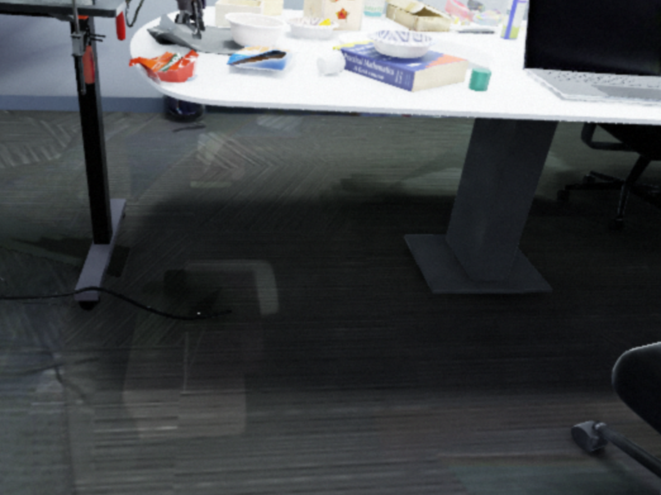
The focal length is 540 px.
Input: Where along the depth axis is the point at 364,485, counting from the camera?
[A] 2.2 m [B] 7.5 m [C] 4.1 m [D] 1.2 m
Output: [D] 1.2 m
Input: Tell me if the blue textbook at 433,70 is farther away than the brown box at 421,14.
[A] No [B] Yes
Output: [A] No
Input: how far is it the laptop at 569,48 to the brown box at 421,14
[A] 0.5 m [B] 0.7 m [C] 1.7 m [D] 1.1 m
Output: [B] 0.7 m
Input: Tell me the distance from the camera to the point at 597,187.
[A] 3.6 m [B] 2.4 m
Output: [B] 2.4 m
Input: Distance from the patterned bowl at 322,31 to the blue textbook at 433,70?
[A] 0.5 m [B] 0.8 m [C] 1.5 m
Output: [A] 0.5 m
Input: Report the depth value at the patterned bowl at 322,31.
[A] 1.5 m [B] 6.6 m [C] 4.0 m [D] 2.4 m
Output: [A] 1.5 m
